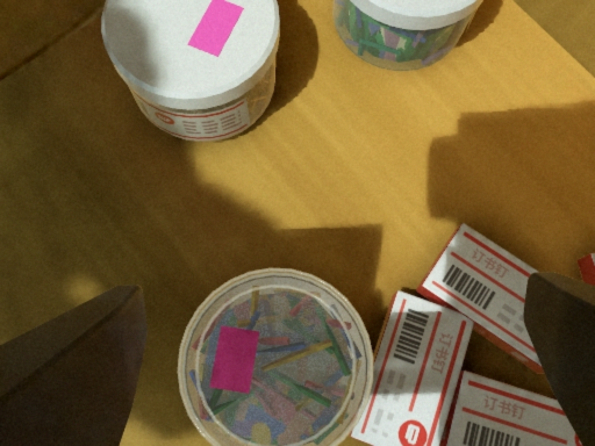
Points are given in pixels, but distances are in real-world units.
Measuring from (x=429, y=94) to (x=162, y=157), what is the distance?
0.108 metres

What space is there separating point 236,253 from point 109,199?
0.171 feet

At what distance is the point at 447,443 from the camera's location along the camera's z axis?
19.0 centimetres

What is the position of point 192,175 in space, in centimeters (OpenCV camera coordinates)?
(-4.0, -1.8, 22.6)

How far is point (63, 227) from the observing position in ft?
0.720

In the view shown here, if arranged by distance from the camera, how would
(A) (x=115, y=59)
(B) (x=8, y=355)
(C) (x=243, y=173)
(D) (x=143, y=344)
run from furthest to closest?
(C) (x=243, y=173) → (A) (x=115, y=59) → (D) (x=143, y=344) → (B) (x=8, y=355)

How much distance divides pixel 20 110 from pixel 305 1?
0.402ft

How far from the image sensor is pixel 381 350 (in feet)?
0.652

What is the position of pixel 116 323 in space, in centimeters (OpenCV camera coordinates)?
(-2.8, 1.5, 9.1)

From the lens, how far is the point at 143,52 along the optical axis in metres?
0.192

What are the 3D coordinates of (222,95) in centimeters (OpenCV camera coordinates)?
(-2.4, -4.1, 19.2)

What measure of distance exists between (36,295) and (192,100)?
9.1 centimetres

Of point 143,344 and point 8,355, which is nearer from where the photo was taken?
point 8,355

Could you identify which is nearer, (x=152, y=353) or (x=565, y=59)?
(x=152, y=353)

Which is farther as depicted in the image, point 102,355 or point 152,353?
point 152,353

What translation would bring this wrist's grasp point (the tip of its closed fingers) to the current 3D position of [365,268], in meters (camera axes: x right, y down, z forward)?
(0.018, 0.001, 0.107)

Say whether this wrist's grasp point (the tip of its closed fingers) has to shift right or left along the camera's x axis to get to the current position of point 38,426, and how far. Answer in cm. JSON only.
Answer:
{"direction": "left", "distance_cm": 3.7}

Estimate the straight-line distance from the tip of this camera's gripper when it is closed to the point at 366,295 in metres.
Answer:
0.107

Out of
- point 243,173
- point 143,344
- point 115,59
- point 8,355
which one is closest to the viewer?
point 8,355

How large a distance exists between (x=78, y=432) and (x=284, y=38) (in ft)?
0.639

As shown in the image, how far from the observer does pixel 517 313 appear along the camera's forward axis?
20.2 cm

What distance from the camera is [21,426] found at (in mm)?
66

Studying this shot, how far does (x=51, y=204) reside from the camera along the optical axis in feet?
0.727

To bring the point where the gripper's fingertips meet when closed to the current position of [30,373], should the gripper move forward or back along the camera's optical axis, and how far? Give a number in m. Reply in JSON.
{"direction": "back", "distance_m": 0.041}

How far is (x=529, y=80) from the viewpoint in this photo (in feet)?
0.785

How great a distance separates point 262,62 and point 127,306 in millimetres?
118

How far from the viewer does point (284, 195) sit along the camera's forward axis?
224 millimetres
